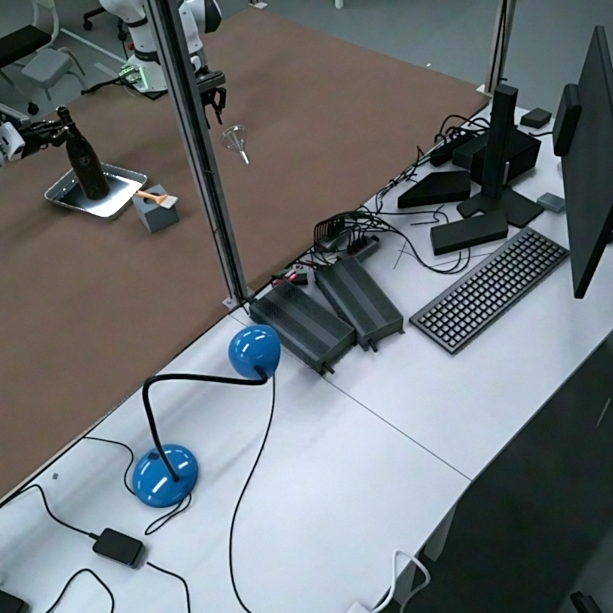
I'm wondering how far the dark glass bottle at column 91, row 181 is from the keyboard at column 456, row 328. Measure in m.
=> 1.13
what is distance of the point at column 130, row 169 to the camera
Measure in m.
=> 1.94
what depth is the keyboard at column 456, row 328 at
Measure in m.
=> 1.42
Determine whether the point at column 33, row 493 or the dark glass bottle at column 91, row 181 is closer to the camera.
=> point at column 33, row 493
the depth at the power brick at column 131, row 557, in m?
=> 1.14
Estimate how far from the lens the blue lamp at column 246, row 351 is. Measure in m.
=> 1.14
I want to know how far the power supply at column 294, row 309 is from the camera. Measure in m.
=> 1.46
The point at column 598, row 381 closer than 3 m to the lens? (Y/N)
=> Y
